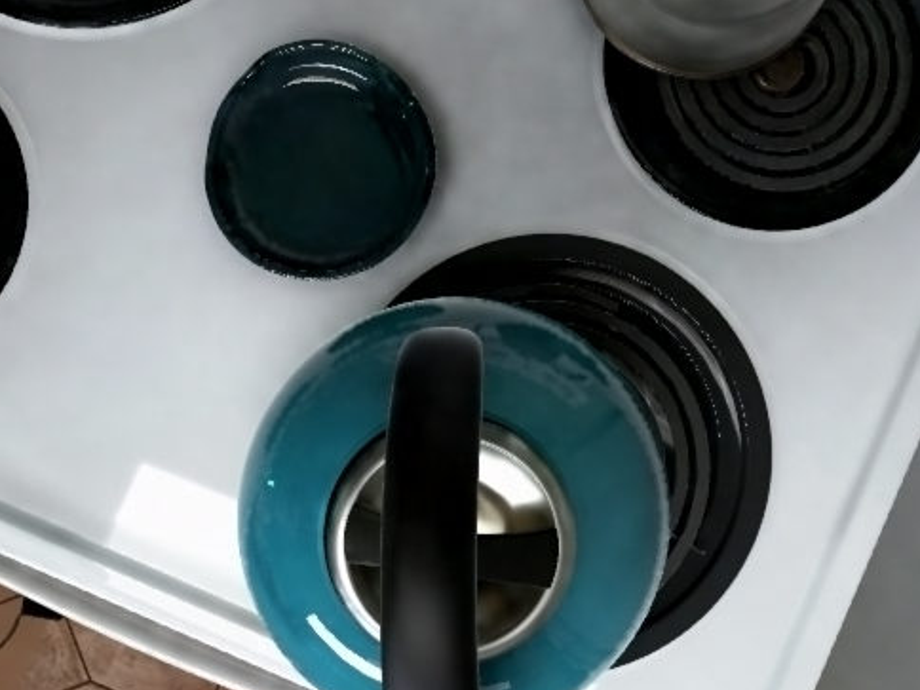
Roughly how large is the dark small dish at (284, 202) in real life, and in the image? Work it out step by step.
Actual size: about 12.6 cm
Opposite edges: (233, 247), (401, 79)
Apparent size = sqrt((401 - 233)^2 + (247 - 79)^2) = 238 px
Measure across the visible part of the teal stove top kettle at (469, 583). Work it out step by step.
Actual size: about 17.4 cm
Opposite edges: (251, 439), (602, 672)
Apparent size = sqrt((602 - 251)^2 + (672 - 439)^2) = 421 px
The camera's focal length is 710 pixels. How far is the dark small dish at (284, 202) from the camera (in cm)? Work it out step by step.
Depth = focal length * actual size / apparent size = 710 * 12.6 / 238 = 37.6 cm
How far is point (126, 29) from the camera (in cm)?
39.8
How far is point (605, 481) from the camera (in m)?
0.279
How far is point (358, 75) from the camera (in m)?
0.387
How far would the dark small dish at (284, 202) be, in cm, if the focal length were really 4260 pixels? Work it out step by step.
Depth = focal length * actual size / apparent size = 4260 * 12.6 / 238 = 225.5 cm
